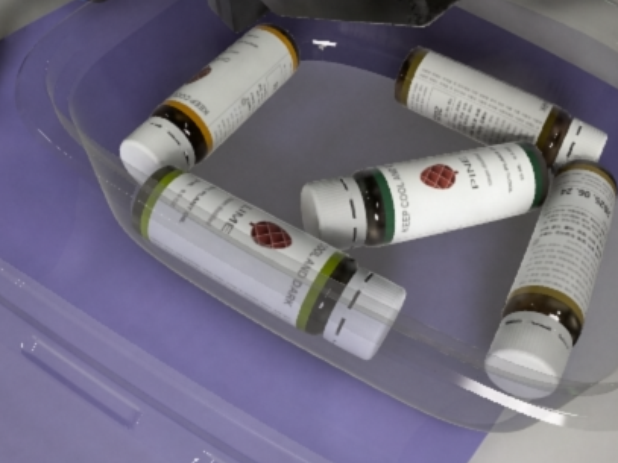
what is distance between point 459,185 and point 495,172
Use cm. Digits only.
1.4
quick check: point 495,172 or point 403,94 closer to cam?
point 495,172
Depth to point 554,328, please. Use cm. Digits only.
14.8
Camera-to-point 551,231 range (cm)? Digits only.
16.9
